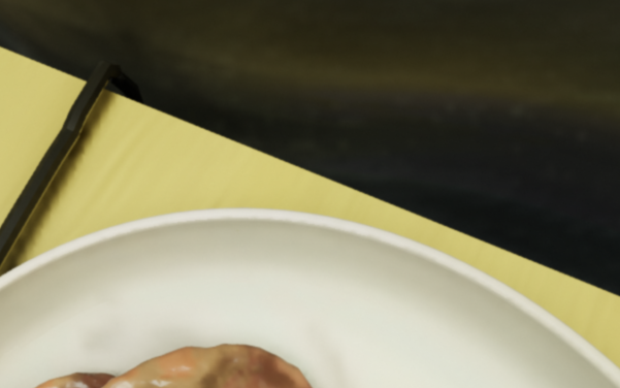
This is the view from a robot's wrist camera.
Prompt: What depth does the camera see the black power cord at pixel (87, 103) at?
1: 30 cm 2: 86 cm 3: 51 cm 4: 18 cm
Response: 4

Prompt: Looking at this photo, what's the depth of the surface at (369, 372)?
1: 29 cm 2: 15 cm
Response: 2

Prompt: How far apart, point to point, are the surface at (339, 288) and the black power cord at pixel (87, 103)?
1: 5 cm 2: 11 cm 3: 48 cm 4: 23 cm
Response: 2

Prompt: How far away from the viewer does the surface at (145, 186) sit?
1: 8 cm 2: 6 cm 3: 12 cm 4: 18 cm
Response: 4

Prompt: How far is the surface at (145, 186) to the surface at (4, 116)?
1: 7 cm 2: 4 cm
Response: 1

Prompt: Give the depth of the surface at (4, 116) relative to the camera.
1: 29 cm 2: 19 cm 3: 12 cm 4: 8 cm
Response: 2

